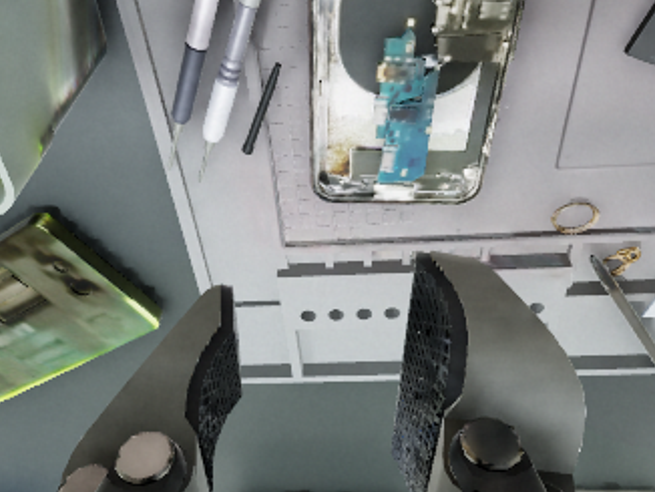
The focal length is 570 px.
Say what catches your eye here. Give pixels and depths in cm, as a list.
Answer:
- blue circuit board (406, 129): 21.7 cm
- precision screwdriver (217, 121): 21.2 cm
- flat rectangular case (3, 318): 28.3 cm

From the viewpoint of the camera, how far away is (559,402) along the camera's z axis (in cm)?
8.2

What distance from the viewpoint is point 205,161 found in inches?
9.04

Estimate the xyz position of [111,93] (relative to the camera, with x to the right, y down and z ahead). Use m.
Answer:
(-0.084, -0.059, 0.219)

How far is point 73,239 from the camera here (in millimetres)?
255

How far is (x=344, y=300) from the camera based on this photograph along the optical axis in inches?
10.70

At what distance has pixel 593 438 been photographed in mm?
365

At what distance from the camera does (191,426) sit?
0.093 m

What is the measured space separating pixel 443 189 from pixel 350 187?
38 mm

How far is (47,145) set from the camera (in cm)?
15.5

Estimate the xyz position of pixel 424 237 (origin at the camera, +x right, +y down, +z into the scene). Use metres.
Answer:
(0.043, -0.004, 0.258)

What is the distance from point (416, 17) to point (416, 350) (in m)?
0.132

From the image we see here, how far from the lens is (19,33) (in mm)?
140
